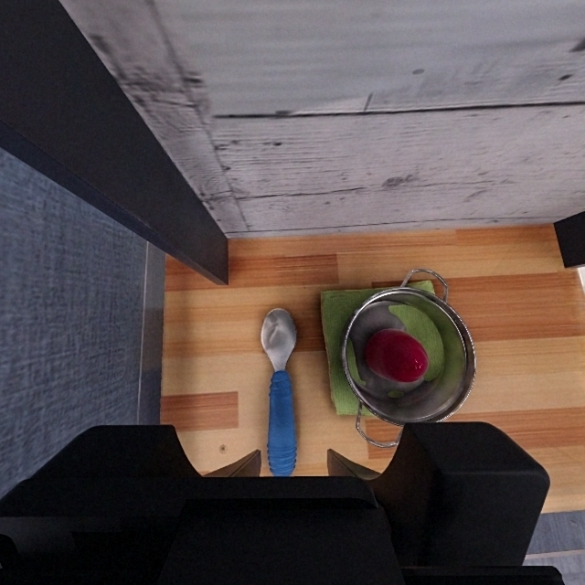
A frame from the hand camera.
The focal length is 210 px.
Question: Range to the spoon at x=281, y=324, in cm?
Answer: 18.8

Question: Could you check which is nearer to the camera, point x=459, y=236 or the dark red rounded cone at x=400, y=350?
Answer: dark red rounded cone at x=400, y=350

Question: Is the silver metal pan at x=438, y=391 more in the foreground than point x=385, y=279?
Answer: Yes

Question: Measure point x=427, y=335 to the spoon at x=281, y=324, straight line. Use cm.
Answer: 12.8

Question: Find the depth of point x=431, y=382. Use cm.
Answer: 17.6

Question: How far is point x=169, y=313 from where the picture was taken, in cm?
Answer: 19.2

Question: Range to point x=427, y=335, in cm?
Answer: 18.1

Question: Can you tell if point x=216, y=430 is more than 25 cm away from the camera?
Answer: No

